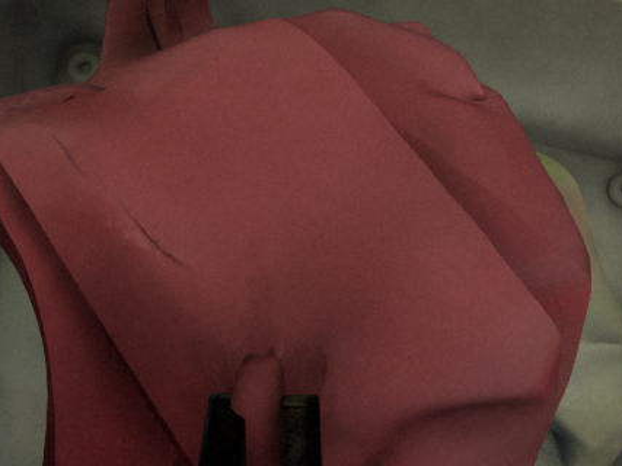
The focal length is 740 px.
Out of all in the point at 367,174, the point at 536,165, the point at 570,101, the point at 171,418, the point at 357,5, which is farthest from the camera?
the point at 570,101

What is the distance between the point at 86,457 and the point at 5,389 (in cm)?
25.8

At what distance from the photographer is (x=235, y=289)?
0.160 meters

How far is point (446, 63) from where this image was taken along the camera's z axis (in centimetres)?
23.1

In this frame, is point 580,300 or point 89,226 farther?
point 580,300

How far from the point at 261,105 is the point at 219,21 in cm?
19.9

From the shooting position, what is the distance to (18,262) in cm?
17.4

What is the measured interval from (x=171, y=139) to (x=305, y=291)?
0.049m

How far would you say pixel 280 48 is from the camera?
197 mm

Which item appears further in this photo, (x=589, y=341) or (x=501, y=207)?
(x=589, y=341)

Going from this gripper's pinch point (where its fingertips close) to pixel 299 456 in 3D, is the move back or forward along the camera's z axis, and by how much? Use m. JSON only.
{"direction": "back", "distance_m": 0.020}

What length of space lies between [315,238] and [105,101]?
0.064m

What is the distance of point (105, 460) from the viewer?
174 mm

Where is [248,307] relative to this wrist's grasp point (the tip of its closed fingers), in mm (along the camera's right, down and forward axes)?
(-4, -23, 14)

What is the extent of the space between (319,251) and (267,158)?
0.028 meters

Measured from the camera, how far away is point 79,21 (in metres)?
0.407

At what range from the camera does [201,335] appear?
6.08 inches

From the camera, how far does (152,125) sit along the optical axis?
175mm

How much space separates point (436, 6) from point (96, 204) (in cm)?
20.3

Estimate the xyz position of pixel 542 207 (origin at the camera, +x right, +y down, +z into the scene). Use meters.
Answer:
(0.065, -0.007, 0.211)

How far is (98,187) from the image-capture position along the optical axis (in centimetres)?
16.5

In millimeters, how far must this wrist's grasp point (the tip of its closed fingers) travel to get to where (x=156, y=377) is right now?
31

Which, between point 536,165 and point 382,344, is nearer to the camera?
point 382,344

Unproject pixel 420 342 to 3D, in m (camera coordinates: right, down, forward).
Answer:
(0.026, 0.026, 0.178)

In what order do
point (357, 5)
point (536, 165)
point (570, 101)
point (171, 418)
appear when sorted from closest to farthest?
point (171, 418), point (536, 165), point (357, 5), point (570, 101)

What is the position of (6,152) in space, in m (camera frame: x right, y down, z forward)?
(-0.069, -0.018, 0.167)

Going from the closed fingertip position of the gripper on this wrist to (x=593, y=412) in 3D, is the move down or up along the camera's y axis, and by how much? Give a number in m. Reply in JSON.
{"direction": "down", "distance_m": 0.043}
